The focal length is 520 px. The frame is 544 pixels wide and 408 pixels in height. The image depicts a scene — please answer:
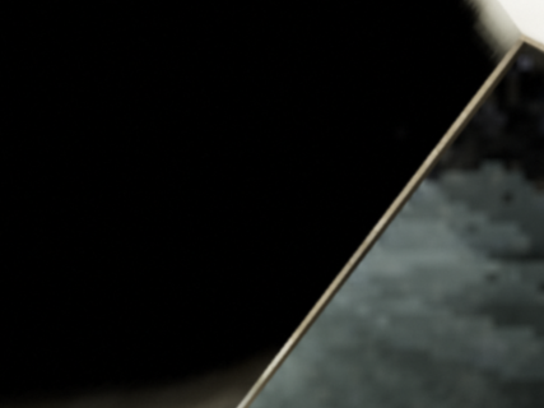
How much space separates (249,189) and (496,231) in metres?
1.113

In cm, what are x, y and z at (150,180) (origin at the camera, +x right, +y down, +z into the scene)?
(-37.0, -7.2, 160.8)

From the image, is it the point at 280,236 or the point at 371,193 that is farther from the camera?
the point at 371,193

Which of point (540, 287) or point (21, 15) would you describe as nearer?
point (21, 15)

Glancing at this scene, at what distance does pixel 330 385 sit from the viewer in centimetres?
263.0

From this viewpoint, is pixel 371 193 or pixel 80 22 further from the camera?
pixel 371 193

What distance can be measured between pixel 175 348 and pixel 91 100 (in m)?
1.263

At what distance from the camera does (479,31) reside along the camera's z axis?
2.061m

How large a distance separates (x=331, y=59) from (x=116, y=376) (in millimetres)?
1499

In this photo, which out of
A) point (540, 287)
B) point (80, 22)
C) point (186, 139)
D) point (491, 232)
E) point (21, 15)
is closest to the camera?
point (21, 15)

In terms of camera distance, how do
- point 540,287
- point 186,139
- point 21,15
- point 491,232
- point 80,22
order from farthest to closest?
point 491,232 → point 540,287 → point 186,139 → point 80,22 → point 21,15

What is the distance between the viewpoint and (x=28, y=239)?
4.903 ft

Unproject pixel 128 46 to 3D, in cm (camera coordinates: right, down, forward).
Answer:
(-35.8, -39.2, 130.8)

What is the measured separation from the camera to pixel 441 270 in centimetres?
235.0

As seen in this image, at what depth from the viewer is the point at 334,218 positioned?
2.310 m

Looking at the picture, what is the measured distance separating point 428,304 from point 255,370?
100.8 cm

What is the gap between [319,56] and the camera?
1677mm

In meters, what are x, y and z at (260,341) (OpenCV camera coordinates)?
(-0.056, 0.689, 2.622)

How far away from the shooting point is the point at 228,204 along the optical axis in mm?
1870

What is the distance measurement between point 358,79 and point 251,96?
44.5 centimetres

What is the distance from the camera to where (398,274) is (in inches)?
97.94

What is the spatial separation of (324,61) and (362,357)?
4.923 ft

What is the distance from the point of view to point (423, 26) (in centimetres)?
186.1
